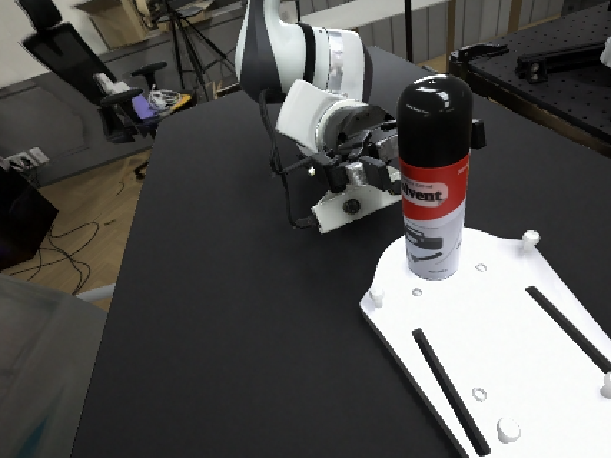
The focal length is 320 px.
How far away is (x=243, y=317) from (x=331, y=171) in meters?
0.207

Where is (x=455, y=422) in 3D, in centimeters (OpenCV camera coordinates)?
(11.0, 14.2, 23.3)

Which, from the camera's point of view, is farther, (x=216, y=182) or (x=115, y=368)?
(x=216, y=182)

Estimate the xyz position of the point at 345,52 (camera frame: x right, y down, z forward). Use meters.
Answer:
(0.052, -0.226, 0.412)

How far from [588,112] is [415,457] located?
546mm

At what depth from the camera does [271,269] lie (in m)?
0.421

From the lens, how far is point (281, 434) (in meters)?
0.279

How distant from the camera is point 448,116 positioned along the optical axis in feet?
0.668

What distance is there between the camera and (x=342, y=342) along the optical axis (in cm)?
32.3

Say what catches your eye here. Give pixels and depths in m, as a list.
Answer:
- black can lid (429, 112): 0.205 m

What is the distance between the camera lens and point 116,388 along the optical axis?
14.02 inches

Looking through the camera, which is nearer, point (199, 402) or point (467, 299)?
point (467, 299)

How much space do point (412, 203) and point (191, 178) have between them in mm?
517

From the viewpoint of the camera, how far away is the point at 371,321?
0.310m

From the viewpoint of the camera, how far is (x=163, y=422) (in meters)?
0.315

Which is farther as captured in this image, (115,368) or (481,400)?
(115,368)

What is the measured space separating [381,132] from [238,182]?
346mm

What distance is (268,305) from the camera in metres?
0.381
